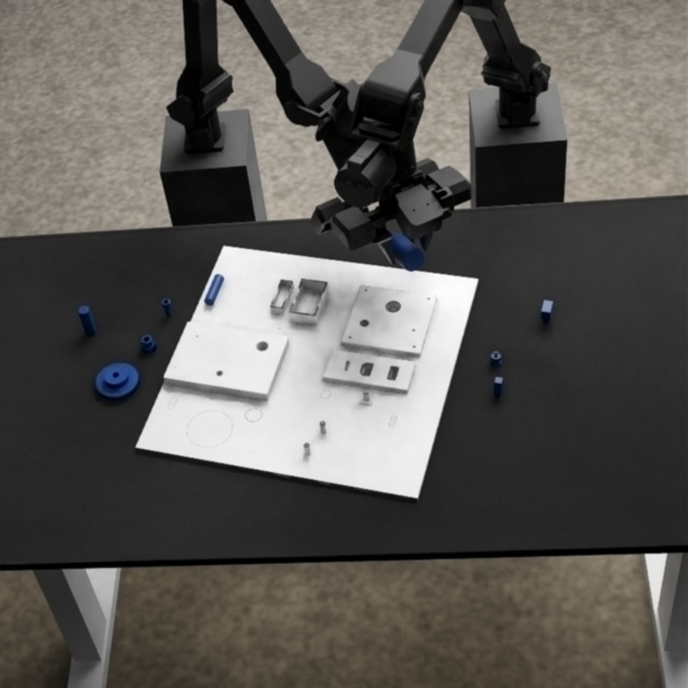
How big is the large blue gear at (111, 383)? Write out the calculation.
True size: about 6.3 cm
Opposite edges: (96, 390), (138, 373)
Size in the image = sqrt((138 - 96)^2 + (390 - 373)^2) = 45 px
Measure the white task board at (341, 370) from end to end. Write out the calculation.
True size: about 38.1 cm
Opposite edges: (179, 341), (448, 390)
Size in the image = sqrt((448 - 179)^2 + (390 - 341)^2) = 273 px
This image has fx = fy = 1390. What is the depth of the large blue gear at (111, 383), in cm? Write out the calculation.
Distance from the camera = focal length * true size / size in the image = 1390 * 6.3 / 45 = 194.6 cm
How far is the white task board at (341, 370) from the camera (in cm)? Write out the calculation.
Distance from the camera = focal length * true size / size in the image = 1390 * 38.1 / 273 = 194.0 cm
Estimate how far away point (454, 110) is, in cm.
339.1
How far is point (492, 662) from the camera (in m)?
2.42
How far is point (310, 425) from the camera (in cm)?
183.8
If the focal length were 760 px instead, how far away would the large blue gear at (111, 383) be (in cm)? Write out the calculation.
Distance from the camera = focal length * true size / size in the image = 760 * 6.3 / 45 = 106.4 cm
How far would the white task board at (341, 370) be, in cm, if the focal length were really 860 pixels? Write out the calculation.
Distance from the camera = focal length * true size / size in the image = 860 * 38.1 / 273 = 120.0 cm
